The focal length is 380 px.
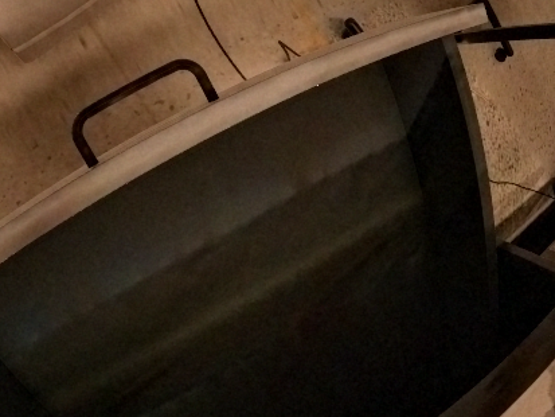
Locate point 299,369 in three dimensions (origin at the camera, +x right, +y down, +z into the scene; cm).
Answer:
(3.0, 18.5, 41.8)

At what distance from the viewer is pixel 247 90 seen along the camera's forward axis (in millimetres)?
221

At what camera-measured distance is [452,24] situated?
274mm

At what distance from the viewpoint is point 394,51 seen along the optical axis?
0.845 feet

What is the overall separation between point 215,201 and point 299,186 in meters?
0.083

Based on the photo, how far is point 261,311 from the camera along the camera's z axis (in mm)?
380

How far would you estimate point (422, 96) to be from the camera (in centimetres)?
35.1

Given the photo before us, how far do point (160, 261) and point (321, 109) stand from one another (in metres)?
0.209

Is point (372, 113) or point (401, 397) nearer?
point (372, 113)

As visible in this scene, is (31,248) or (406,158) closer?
(31,248)

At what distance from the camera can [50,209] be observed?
0.621ft

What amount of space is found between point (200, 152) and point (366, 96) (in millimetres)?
180

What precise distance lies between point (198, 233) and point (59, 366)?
194 mm

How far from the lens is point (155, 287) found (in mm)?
331

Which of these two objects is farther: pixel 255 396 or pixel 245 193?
pixel 255 396

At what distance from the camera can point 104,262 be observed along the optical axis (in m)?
0.308

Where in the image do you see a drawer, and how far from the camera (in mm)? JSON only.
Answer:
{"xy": [245, 283], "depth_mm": 366}

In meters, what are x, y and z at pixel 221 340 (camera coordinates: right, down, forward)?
(-0.056, 0.135, 0.370)
